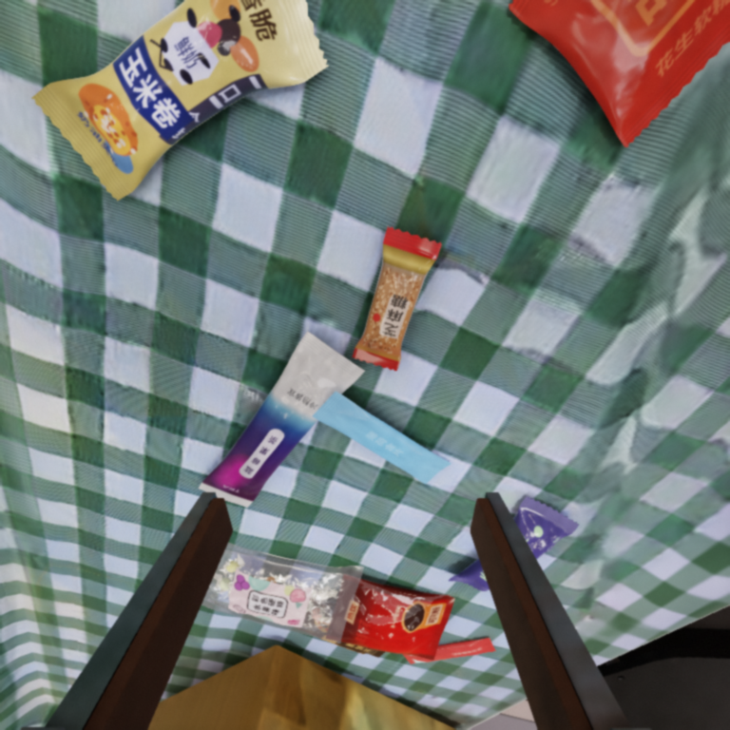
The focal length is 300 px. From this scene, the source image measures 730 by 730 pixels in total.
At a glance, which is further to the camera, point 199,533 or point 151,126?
point 151,126

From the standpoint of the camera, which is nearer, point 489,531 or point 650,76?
point 489,531

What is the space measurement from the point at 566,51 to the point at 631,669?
72.2 cm

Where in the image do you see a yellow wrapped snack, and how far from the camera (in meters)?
(132,95), 0.114 meters

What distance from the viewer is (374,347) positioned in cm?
16.6

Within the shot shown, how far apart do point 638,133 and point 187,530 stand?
0.701 feet

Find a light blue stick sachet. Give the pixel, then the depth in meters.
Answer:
(406, 451), 0.198 meters

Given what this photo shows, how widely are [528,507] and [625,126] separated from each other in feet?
0.73

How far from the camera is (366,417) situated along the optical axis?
0.18 metres

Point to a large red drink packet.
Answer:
[369,613]

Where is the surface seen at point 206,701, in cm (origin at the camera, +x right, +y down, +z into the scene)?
(-17.8, 37.9, 33.8)

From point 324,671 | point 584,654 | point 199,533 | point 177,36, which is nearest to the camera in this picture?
point 584,654

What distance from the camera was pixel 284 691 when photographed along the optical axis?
0.30 m

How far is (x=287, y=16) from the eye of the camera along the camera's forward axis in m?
0.11

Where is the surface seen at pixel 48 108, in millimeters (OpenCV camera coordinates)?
(-129, -104, 122)

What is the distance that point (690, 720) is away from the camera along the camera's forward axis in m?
0.50

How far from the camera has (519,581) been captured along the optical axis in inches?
2.64

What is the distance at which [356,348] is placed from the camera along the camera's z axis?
171mm

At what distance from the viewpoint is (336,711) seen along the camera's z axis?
0.32 m

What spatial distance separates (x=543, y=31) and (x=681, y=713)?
0.91 m
